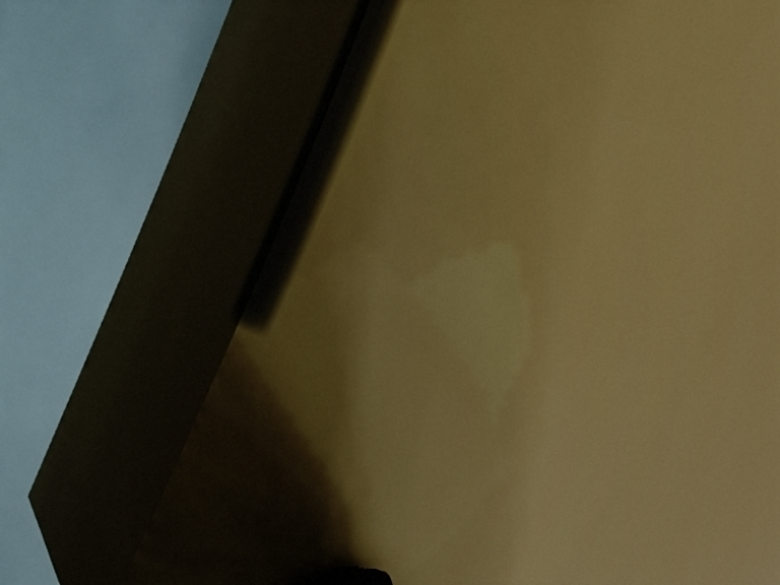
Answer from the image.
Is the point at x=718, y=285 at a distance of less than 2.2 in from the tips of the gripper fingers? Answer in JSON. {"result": false}
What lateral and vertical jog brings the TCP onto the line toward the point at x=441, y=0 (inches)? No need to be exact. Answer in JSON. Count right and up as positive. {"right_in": 0, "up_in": 3}
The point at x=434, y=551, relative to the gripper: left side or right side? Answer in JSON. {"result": "right"}
